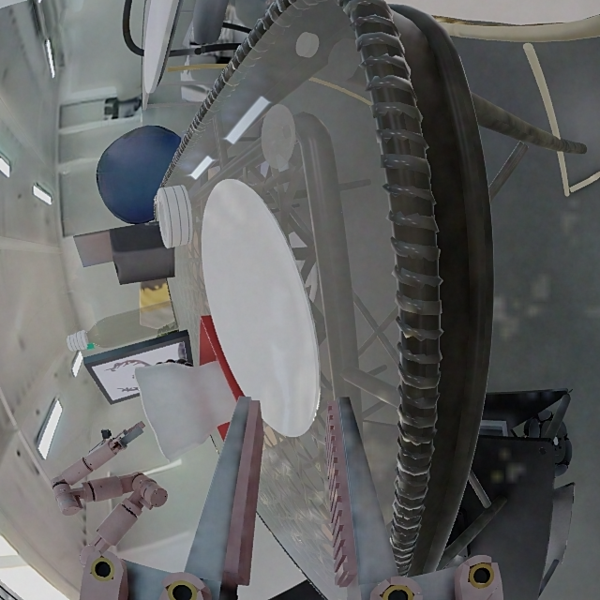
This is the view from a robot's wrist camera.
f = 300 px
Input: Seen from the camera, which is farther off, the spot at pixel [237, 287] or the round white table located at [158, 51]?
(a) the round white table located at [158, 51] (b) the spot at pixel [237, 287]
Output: (a) the round white table located at [158, 51]
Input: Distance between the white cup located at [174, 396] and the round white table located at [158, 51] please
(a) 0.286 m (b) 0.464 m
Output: (b) 0.464 m
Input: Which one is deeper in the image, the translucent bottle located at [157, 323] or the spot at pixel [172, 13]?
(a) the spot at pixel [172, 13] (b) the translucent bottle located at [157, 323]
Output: (b) the translucent bottle located at [157, 323]
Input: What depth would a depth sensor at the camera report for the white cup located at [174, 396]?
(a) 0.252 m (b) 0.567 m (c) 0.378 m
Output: (a) 0.252 m
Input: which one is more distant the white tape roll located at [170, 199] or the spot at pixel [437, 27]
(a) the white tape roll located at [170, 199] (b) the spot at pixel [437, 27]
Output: (a) the white tape roll located at [170, 199]
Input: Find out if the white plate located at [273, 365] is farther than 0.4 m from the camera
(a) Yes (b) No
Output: (b) No
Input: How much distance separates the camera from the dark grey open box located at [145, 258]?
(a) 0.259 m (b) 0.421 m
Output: (b) 0.421 m
